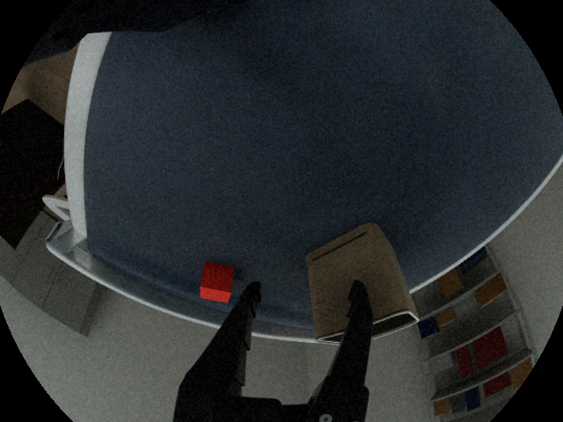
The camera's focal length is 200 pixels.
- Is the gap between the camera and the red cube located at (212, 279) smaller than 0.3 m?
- yes
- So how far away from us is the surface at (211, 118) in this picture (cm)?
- 9.9 cm.
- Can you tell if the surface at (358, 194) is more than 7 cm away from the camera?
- yes
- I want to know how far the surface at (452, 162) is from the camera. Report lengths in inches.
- Maybe 4.6 in.
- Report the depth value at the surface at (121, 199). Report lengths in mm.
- The camera is 133 mm from the surface at (121, 199).
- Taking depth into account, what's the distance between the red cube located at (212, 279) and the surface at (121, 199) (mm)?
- Roughly 110 mm in a straight line.
